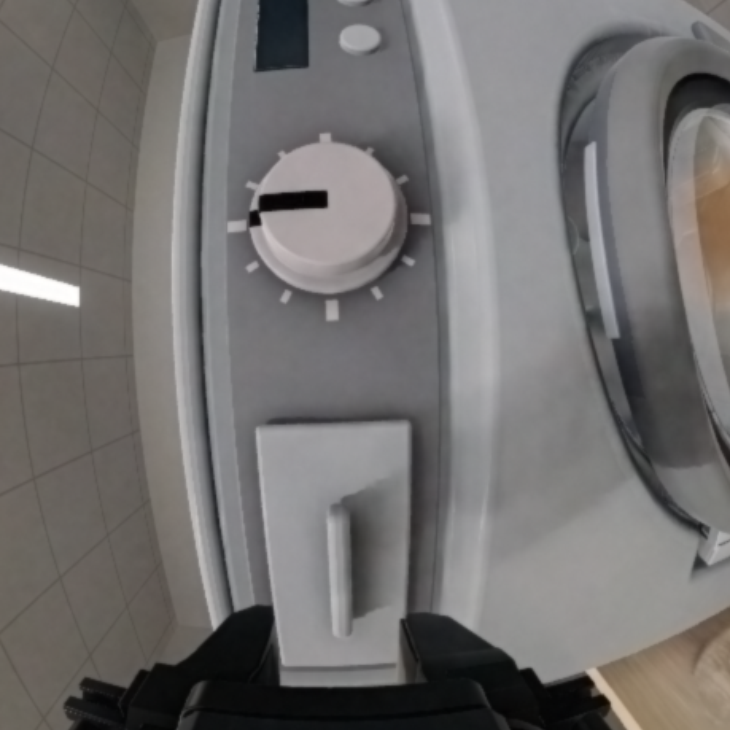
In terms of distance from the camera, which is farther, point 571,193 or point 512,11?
point 571,193

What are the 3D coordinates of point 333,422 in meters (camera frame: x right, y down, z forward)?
(-0.010, 0.018, 0.126)

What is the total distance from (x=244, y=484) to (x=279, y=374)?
0.127 feet

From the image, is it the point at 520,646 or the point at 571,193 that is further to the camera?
the point at 571,193

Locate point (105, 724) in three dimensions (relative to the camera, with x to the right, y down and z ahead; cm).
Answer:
(-4.3, 6.0, 3.7)

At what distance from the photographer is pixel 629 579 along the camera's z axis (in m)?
0.123

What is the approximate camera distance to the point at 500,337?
0.114 metres

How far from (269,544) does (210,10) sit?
0.715 feet

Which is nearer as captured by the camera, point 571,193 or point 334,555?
point 334,555

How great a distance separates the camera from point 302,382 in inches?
4.91

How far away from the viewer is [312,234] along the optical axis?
105 millimetres

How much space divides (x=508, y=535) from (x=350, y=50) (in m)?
0.181

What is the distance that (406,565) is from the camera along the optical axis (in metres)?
0.125

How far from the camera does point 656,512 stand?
12.2 centimetres

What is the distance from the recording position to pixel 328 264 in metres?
0.106

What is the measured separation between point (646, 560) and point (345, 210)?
0.173m

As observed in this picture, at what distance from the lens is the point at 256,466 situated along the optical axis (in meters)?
0.125
